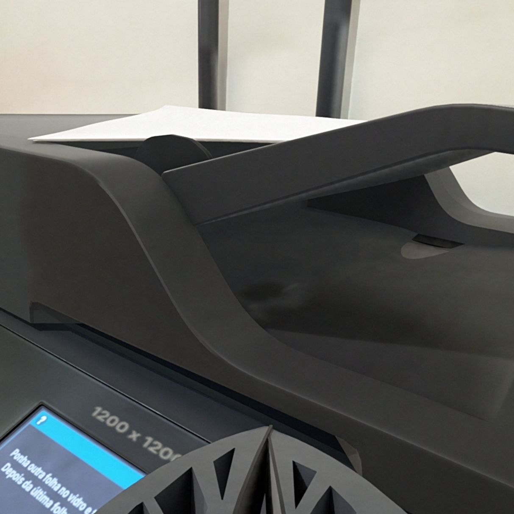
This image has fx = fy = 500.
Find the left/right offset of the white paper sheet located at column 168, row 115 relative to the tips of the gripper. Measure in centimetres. Should be 8.7 centimetres left.
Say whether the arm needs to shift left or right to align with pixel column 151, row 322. Should be left.
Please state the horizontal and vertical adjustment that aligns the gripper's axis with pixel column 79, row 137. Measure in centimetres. It's 8.1 centimetres left and 8.2 centimetres up in the gripper's frame.
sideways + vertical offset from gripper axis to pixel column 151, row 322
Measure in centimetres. The sideways and vertical offset from the gripper's axis to pixel column 151, row 322 is 4.0 centimetres left and 1.9 centimetres up.
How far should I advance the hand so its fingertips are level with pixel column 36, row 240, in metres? 0.087 metres or so.
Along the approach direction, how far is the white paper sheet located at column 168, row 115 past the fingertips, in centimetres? 30.7 centimetres more.
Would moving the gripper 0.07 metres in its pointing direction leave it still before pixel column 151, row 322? nope
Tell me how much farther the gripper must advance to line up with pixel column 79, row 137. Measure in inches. About 4.3 inches.
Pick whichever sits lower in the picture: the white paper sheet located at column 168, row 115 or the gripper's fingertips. The gripper's fingertips are lower in the picture.
